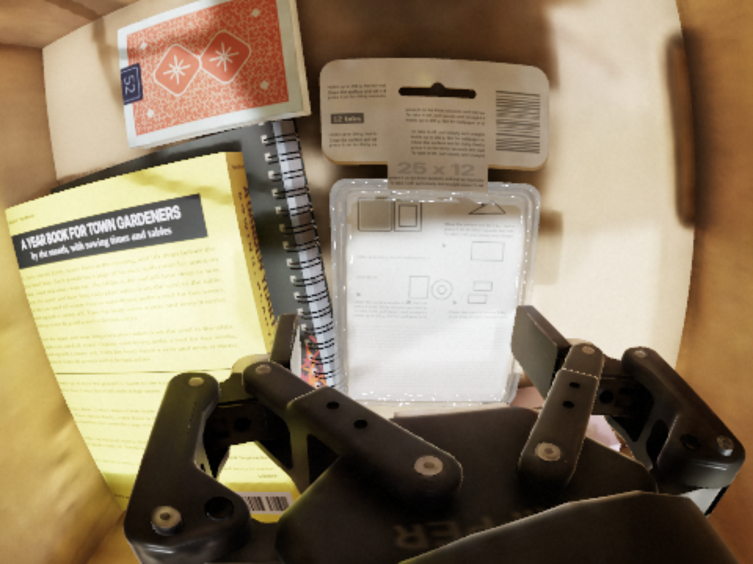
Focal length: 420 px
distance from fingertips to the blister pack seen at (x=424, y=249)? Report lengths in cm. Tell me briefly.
3 cm, roughly.
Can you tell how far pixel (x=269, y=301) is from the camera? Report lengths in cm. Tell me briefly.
About 20 cm from the camera.
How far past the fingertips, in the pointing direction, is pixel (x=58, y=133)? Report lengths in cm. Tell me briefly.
7 cm or so.
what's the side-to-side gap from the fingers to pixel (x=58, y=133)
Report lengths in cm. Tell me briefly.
Should be 20 cm to the left.
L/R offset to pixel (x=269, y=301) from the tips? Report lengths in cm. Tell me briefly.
Probably 6 cm to the left.
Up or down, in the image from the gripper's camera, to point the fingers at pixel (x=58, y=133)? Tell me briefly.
Needs to go up.
